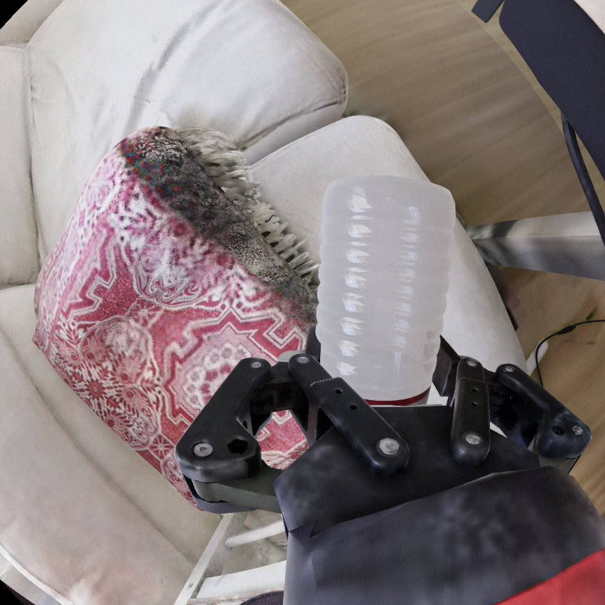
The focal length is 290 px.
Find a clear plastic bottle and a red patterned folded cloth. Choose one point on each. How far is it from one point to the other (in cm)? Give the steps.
Clear plastic bottle: pixel (391, 308), depth ≈ 11.4 cm
Red patterned folded cloth: pixel (126, 295), depth ≈ 25.4 cm
Difference across the image ≈ 22.8 cm
Depth difference = 25.4 − 11.4 = 14.0 cm
Distance = √(difference across the image² + depth difference²) = √(22.8² + 14.0²) = 26.8 cm
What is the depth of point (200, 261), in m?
0.262
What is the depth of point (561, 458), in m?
0.068
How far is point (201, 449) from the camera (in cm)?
6.7
